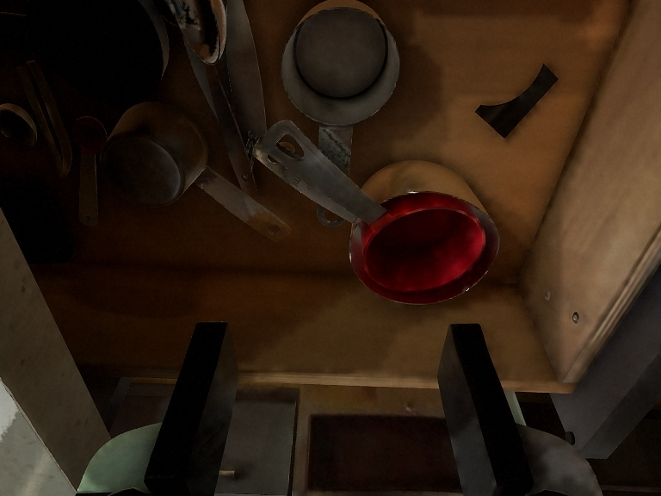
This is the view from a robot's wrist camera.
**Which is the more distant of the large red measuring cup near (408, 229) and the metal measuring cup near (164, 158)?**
large red measuring cup

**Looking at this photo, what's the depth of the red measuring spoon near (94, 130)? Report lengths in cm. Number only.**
26.8

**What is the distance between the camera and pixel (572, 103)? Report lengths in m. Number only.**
0.255

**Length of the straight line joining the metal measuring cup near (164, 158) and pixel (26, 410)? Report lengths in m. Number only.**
0.132

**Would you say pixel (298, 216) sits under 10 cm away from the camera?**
no

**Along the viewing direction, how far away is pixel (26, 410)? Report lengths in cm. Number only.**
17.9

